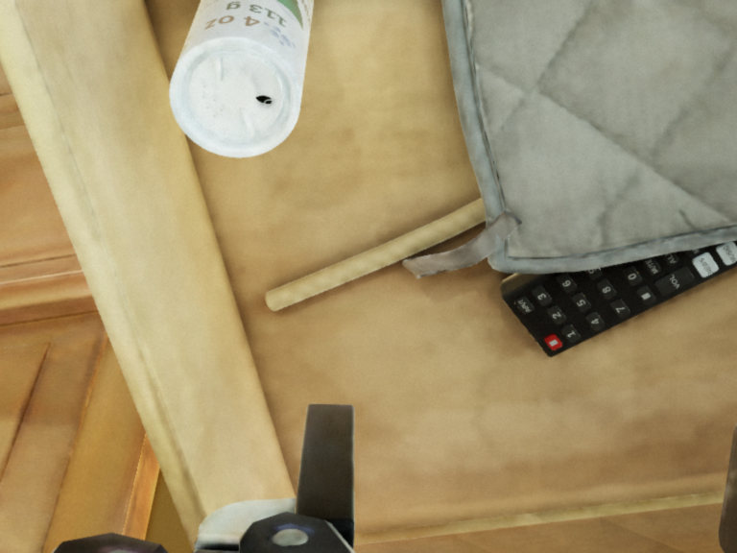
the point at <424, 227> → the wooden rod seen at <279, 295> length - 0.07 m.
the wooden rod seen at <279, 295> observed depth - 0.47 m.
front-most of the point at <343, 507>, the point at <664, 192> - The point at <343, 507>.
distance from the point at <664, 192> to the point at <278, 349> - 0.19 m.
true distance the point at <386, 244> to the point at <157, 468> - 0.13 m.
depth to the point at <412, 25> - 0.41 m.
